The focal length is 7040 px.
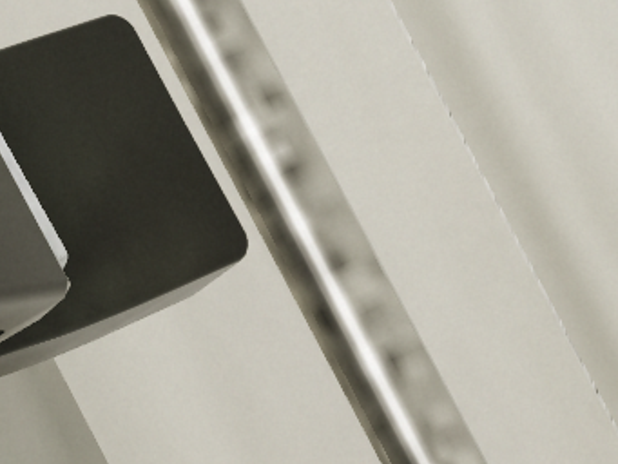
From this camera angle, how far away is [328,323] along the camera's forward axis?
1.894ft

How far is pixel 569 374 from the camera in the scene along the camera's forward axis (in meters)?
0.669

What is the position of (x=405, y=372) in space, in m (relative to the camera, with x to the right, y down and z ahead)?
(0.008, 0.011, 0.576)

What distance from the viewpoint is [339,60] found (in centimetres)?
71.4

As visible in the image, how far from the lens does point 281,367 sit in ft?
2.932

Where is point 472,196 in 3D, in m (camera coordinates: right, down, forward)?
(0.016, -0.003, 0.674)

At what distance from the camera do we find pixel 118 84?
1.745ft

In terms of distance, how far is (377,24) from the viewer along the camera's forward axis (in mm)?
678

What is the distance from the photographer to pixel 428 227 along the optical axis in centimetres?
71.1

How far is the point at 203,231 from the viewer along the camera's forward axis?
0.531m

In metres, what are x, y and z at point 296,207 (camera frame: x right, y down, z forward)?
(-0.001, -0.002, 0.578)

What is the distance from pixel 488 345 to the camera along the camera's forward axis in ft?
2.333
